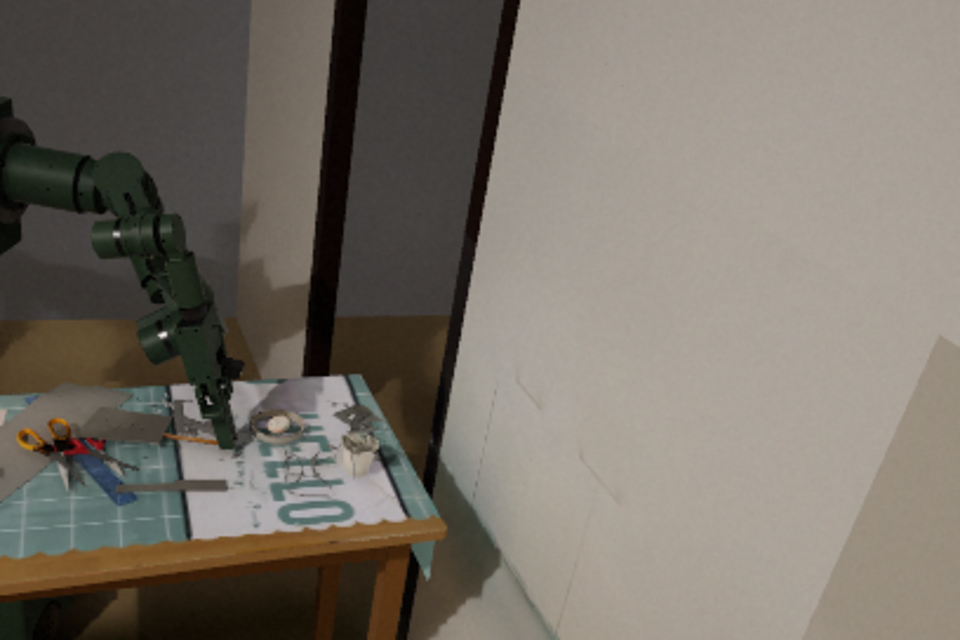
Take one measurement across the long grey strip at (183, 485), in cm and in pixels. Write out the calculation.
Physical span ≈ 15.9 cm
Edges: (115, 487), (228, 485)
Apparent span = √((228 - 115)² + (487 - 485)²) = 113 px
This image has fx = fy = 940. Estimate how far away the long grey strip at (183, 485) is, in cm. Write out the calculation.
Distance from the camera = focal length · physical span / apparent span = 940 · 15.9 / 113 = 132.3 cm
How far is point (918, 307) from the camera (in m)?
0.818
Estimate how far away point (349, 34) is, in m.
2.233
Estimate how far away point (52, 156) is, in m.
1.696
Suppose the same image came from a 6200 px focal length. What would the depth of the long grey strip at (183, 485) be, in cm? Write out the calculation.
Distance from the camera = focal length · physical span / apparent span = 6200 · 15.9 / 113 = 872.4 cm
